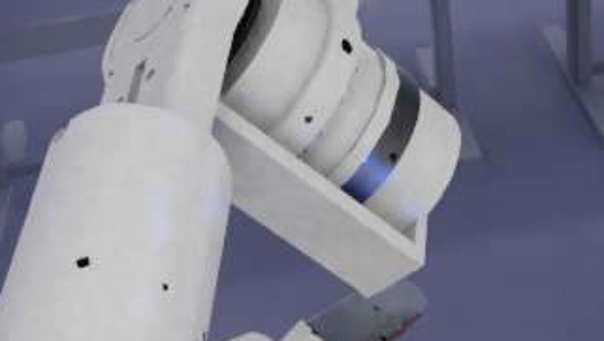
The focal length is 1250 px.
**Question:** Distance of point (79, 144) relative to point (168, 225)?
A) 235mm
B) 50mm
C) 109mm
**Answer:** B)

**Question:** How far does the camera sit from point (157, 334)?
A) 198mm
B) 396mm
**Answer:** B)

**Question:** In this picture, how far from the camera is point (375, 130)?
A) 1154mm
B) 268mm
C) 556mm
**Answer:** C)

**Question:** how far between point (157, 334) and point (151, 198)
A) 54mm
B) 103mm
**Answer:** A)

